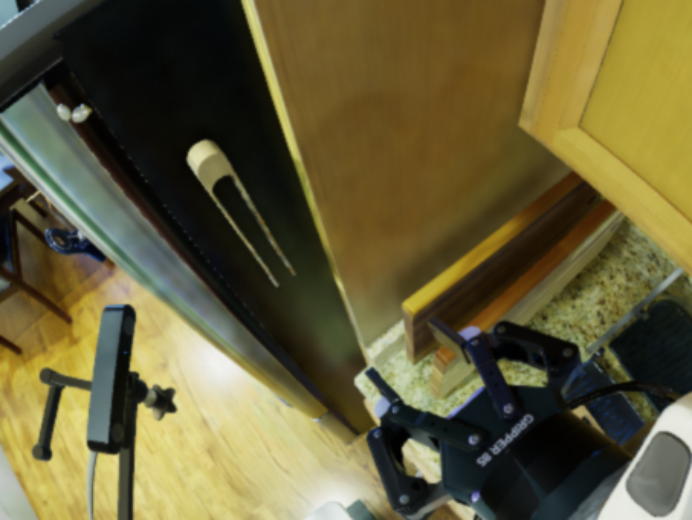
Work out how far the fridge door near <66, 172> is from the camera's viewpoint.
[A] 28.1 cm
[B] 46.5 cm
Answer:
[A]
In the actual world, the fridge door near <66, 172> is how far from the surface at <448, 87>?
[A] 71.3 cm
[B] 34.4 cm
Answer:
[B]
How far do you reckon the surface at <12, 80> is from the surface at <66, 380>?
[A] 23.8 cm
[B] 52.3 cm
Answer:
[B]
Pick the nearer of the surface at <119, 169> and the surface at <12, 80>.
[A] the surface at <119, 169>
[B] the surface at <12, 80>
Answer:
[B]
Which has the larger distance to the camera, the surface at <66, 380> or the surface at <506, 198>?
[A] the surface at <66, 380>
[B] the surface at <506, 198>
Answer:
[B]
